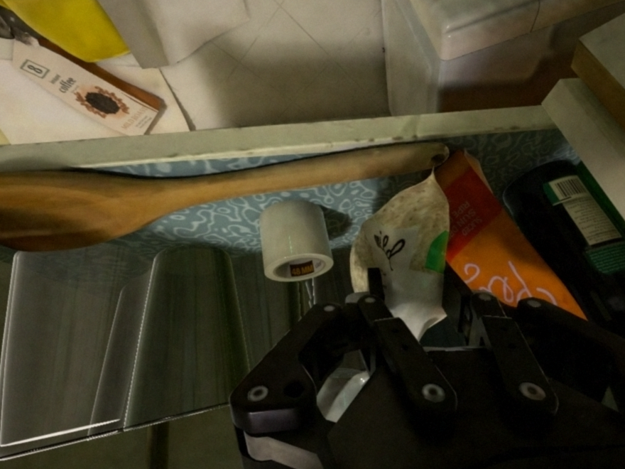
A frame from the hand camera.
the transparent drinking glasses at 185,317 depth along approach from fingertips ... 2.9 centimetres
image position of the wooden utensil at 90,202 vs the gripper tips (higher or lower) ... higher
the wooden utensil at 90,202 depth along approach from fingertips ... 1.6 centimetres
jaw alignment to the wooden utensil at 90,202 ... left by 19.2 centimetres; up by 4.7 centimetres
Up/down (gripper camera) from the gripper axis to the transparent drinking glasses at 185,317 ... down
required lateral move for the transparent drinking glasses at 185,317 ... left
